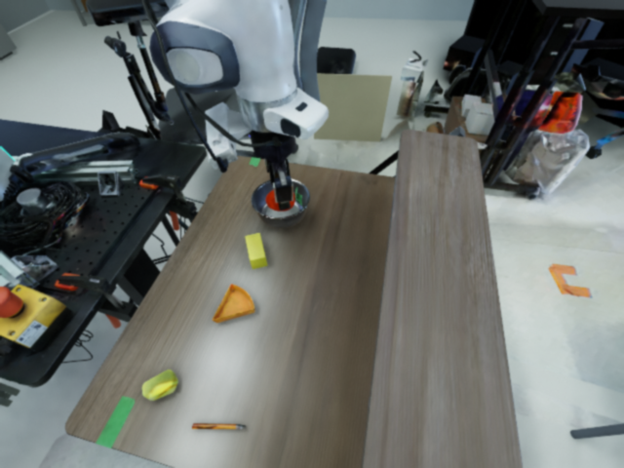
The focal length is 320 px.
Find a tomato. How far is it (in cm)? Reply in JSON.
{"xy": [269, 200], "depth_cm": 61.0}
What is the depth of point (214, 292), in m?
0.57
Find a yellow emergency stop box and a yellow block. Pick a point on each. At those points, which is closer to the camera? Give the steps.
Yellow emergency stop box: at (39, 310), depth ~ 49.7 cm
Yellow block: at (254, 261), depth ~ 58.6 cm
Compare the depths: 49.7 < 58.6
Closer to the camera: yellow emergency stop box
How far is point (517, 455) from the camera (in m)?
0.31
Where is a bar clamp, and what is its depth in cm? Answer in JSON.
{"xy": [121, 308], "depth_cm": 60.5}
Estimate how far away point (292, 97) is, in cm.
45.2
